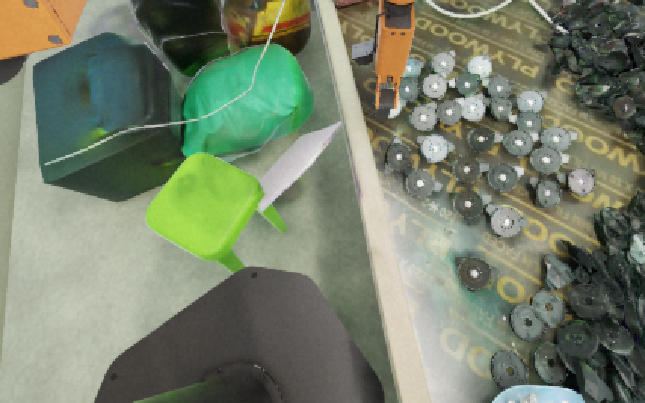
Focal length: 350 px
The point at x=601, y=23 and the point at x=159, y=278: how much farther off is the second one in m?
0.659
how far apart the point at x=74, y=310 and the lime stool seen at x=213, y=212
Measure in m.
0.703
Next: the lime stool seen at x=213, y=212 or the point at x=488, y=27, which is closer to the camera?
point at x=488, y=27
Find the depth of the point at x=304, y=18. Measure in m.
1.390
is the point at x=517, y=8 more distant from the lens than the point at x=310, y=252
No.
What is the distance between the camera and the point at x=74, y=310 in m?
1.243
